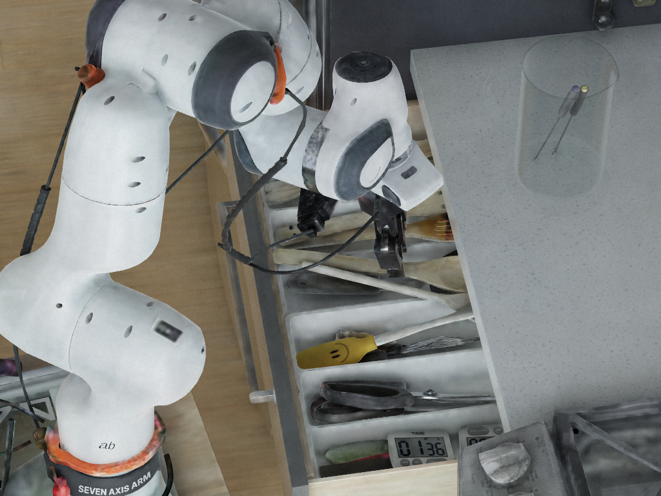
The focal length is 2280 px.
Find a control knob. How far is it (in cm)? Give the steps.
Position in the image: (507, 469)
Opposite edges: (486, 473), (529, 455)
Size in pixels = √((529 − 486)² + (473 − 455)²) = 47 px
Actual size ≈ 5.3 cm
Depth = focal length × actual size ÷ size in pixels = 2280 × 5.3 ÷ 47 = 257.1 cm
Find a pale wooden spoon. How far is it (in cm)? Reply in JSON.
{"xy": [459, 305], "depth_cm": 294.7}
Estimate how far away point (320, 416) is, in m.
2.830
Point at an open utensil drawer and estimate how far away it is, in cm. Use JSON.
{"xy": [286, 440], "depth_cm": 273.1}
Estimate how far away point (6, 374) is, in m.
2.802
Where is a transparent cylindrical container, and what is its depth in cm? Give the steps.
Position in the image: (540, 171)
Opposite edges: (539, 213), (555, 35)
Size in pixels = √((555 − 539)² + (213 − 35)²) = 179 px
Actual size ≈ 23.3 cm
Depth = focal length × actual size ÷ size in pixels = 2280 × 23.3 ÷ 179 = 296.8 cm
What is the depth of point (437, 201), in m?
3.083
